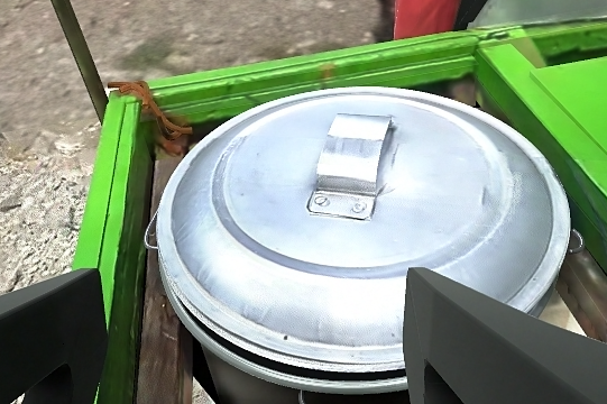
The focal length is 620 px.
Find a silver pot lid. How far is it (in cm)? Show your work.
Pixel: (315, 214)
Opposite edges: (155, 229), (569, 229)
Apparent size = 569 - 155 = 414 px
Real size ~ 25.9 cm
Depth = focal length * real size / apparent size = 620 * 25.9 / 414 = 38.8 cm
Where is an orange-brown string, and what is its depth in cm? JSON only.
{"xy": [162, 119], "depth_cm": 54.4}
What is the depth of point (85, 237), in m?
0.43
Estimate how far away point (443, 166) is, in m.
0.40
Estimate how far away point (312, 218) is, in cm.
37.1
